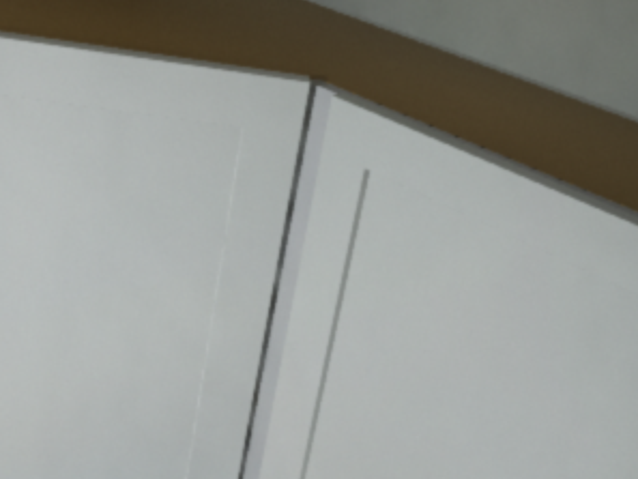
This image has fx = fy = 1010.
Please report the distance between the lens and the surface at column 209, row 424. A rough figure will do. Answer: Roughly 117 centimetres.
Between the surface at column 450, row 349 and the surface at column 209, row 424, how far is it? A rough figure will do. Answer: About 33 centimetres, straight-line.
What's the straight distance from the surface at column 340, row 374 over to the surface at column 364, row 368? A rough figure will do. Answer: Straight line: 3 centimetres.
